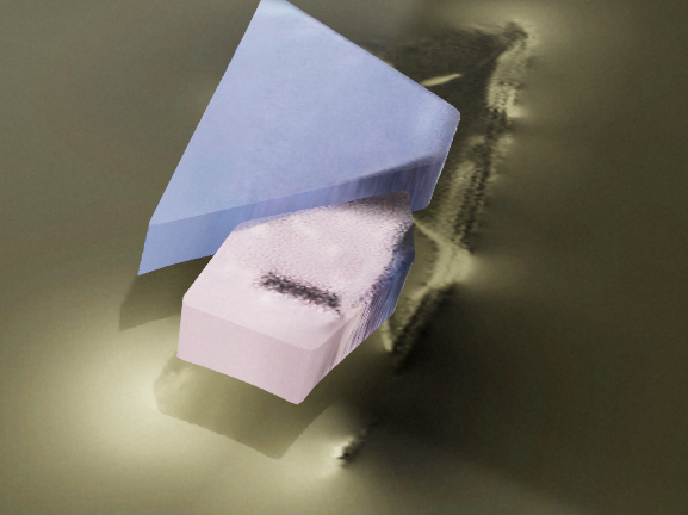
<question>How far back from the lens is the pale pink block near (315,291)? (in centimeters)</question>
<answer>90.5</answer>
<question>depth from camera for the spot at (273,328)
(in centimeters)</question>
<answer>87.3</answer>
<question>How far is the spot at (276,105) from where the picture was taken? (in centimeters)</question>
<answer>106.8</answer>
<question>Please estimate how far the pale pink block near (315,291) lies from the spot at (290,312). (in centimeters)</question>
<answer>2.5</answer>
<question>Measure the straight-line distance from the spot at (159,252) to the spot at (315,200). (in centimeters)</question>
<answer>9.5</answer>
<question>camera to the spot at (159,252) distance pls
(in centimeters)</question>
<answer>94.8</answer>
